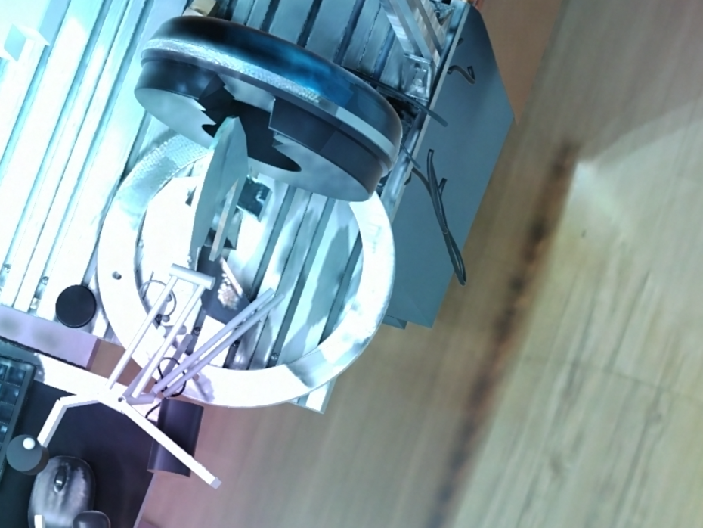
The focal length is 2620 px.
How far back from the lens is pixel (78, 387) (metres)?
That's 2.52 m.

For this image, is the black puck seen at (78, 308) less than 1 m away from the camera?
nope

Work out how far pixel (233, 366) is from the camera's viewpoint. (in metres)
Approximately 2.48 m.

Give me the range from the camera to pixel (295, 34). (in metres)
Depth: 2.54 m.

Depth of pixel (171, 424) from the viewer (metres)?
Approximately 2.34 m.

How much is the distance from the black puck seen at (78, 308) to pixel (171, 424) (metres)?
Roughly 0.22 m.

